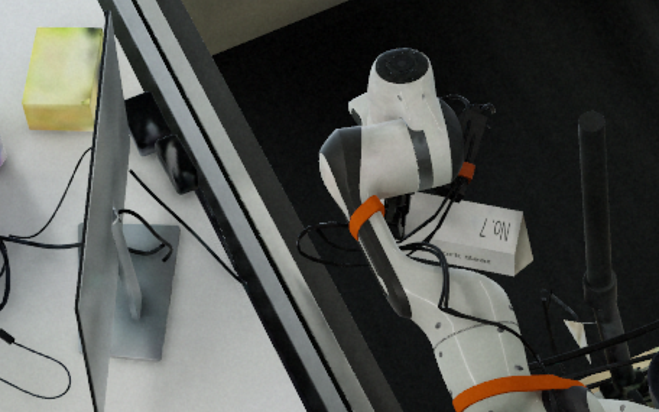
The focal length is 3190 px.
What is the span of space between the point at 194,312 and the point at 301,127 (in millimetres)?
1180

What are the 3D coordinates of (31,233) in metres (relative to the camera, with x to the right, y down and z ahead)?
(-0.477, 0.044, 5.093)

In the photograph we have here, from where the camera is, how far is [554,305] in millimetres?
5812

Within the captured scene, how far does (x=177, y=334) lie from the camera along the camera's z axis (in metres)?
4.954

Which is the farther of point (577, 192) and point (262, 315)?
point (577, 192)

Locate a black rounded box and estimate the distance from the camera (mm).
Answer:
(182,169), 5075 mm

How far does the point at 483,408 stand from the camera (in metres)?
3.935

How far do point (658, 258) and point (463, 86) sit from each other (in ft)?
1.795

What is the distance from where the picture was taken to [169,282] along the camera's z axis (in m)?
5.003

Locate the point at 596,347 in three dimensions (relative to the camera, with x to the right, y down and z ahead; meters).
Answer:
(0.384, 0.204, 4.601)

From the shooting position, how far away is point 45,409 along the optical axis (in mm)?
4895

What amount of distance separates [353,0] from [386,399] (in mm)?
1410

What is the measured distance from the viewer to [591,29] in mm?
6177

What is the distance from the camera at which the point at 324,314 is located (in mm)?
5164

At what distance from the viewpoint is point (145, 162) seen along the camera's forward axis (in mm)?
5155

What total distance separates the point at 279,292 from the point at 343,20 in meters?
1.201

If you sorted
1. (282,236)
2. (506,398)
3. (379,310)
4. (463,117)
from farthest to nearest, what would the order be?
(379,310) > (282,236) > (463,117) > (506,398)

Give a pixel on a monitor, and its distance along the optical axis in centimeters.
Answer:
(136, 323), 496.3 centimeters

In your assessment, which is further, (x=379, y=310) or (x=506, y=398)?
(x=379, y=310)
